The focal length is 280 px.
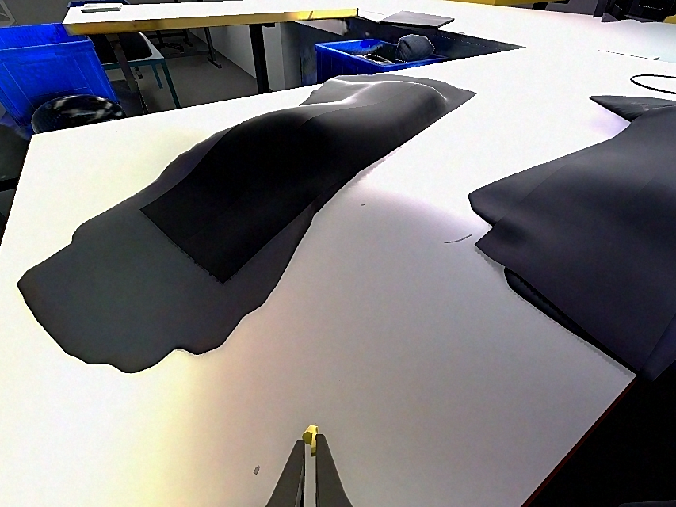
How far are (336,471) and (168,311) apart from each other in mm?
143

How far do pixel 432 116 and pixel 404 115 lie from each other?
71 millimetres

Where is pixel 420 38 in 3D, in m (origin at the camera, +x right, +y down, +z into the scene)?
(0.330, -0.887, 1.172)

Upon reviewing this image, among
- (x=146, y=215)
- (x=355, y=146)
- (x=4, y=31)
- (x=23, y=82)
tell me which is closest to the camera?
(x=146, y=215)

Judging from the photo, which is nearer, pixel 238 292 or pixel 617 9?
pixel 238 292

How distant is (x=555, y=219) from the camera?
24.9cm

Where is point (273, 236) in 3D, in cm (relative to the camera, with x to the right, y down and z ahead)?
(-5.3, -1.4, 21.5)

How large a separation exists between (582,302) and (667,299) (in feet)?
0.190

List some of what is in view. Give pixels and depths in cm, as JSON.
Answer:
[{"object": "black fabric panel", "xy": [223, 209], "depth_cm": 24.0}]

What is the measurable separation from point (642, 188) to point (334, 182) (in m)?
0.268

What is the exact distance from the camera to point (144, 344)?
0.158 meters

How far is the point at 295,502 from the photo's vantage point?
0.256 feet

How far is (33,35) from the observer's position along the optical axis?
1.057 metres

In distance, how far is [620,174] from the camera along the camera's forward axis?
278mm

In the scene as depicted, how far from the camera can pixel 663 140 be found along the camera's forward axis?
0.340 m

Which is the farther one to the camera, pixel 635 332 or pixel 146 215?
pixel 146 215

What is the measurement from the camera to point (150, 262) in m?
0.201

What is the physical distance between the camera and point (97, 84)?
982 millimetres
